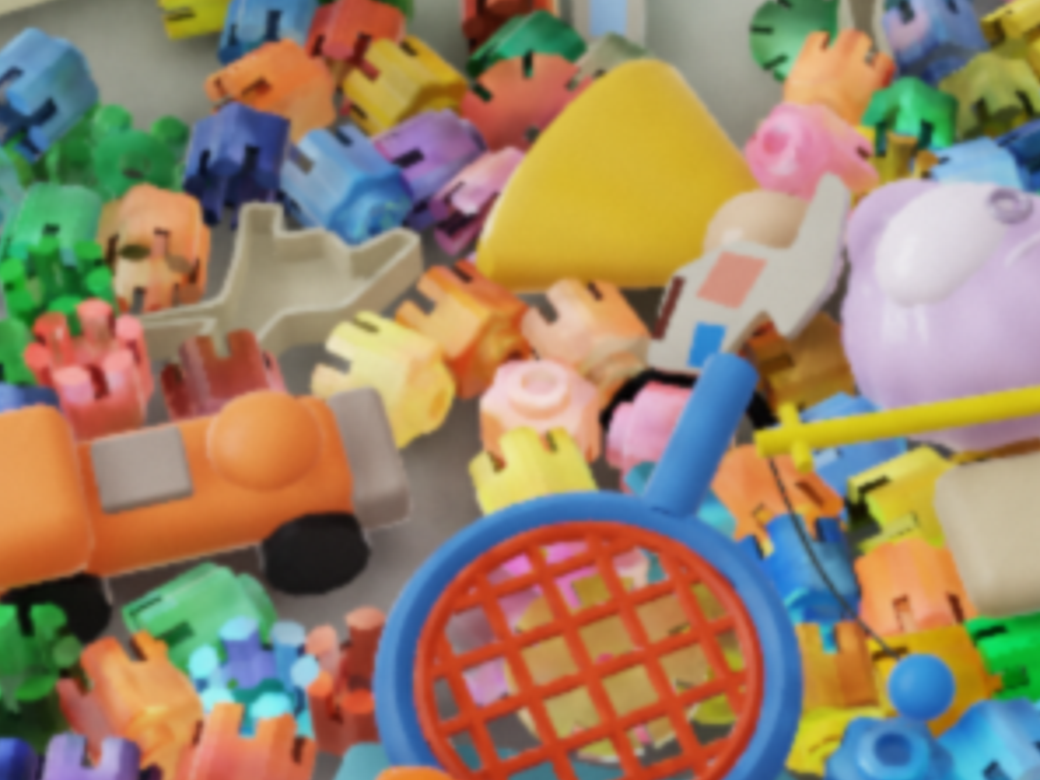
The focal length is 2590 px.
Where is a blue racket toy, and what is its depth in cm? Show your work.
Location: (765, 732)
Endpoints: (378, 648), (773, 587)
Span in the image = √((773 - 378)² + (648 - 587)²) = 400 px
True span ≈ 5.8 cm
Depth = focal length · true span / span in the image = 2590 · 5.8 / 400 = 37.6 cm
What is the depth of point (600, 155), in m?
0.439
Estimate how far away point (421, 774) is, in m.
0.347
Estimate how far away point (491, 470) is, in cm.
41.0
